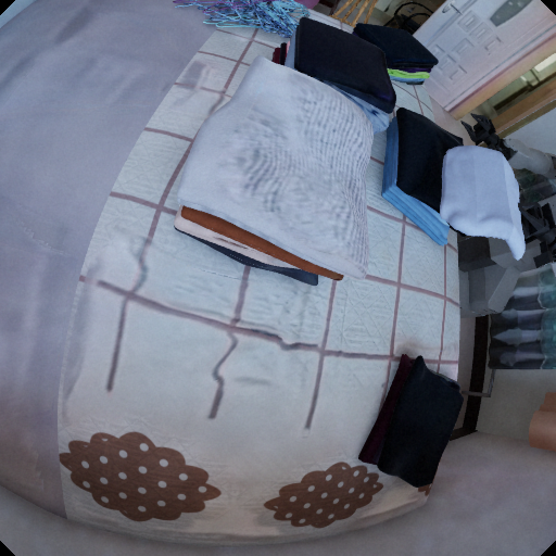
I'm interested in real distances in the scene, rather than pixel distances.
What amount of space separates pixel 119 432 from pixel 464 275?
4.661 ft

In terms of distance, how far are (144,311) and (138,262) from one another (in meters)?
0.080

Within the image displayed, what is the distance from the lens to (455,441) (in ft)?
3.327

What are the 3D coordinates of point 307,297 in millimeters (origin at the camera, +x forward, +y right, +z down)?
(473, 54, 34)

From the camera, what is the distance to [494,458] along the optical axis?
2.271 feet

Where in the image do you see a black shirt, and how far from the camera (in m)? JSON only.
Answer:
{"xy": [424, 450], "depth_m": 0.449}

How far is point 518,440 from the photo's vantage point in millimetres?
825

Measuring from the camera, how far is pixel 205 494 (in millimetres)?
335

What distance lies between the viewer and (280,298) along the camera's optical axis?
1.492 feet

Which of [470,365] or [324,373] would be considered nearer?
[324,373]

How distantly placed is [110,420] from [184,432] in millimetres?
124

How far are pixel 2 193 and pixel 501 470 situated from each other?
5.717 feet

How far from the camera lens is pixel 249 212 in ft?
0.972

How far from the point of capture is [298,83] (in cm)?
30.0

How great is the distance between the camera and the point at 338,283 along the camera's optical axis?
49.7cm

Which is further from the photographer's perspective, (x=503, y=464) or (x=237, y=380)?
(x=503, y=464)

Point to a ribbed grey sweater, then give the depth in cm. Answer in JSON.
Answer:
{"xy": [316, 158], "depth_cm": 33.2}

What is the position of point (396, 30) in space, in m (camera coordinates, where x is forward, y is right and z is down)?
(0.664, 0.492, -1.022)

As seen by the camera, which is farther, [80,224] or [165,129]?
[165,129]
